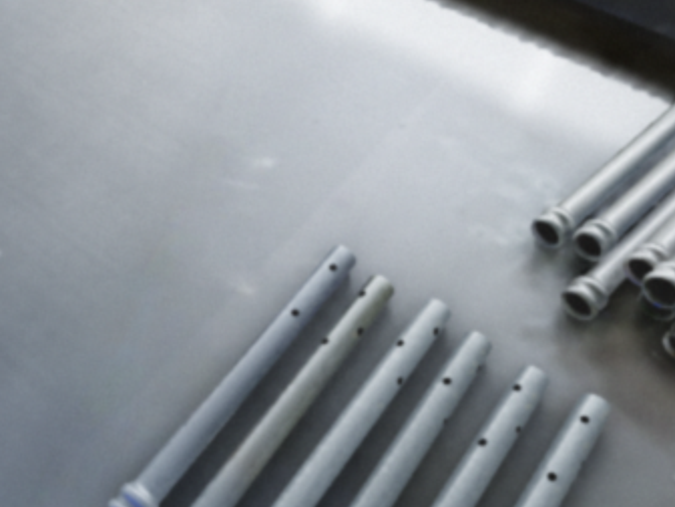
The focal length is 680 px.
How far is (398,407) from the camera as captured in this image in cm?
24.6

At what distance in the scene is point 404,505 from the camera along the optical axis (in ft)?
0.749

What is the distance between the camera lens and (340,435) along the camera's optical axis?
227mm

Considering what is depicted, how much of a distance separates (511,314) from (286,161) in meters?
0.116

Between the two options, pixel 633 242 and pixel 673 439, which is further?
pixel 633 242

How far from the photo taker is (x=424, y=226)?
0.945 ft

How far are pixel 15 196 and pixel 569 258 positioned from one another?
23.6 centimetres

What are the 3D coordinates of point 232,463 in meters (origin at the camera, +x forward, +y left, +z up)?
(0.220, 0.035, -0.070)

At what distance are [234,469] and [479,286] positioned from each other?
0.121 meters

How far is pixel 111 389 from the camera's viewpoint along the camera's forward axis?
0.244 meters

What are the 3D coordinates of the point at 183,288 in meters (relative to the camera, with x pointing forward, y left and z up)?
(0.267, 0.062, -0.014)

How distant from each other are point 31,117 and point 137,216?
0.261ft

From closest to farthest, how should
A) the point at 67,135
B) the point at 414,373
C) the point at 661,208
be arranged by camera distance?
the point at 414,373
the point at 661,208
the point at 67,135

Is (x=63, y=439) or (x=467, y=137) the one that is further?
(x=467, y=137)

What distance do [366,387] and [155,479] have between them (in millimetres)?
78

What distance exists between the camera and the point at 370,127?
315 mm

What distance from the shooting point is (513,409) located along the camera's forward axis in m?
0.236

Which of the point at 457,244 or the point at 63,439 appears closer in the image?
the point at 63,439

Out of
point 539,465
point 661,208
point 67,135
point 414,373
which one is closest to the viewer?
point 539,465

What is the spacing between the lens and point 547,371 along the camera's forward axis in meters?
0.257

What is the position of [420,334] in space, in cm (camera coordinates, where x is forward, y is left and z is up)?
(24.9, -3.0, -3.0)

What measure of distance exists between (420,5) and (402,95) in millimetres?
65

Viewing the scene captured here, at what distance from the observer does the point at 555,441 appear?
0.770 ft
